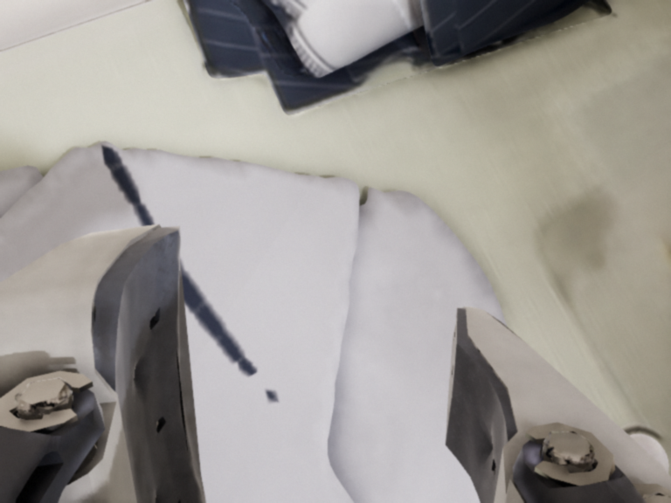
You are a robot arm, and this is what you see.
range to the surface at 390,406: 23.2cm
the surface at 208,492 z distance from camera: 21.2cm
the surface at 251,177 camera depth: 25.5cm
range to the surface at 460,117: 27.3cm
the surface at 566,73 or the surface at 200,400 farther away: the surface at 566,73
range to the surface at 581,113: 27.5cm
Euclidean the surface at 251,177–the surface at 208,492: 13.0cm
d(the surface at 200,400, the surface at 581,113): 21.7cm
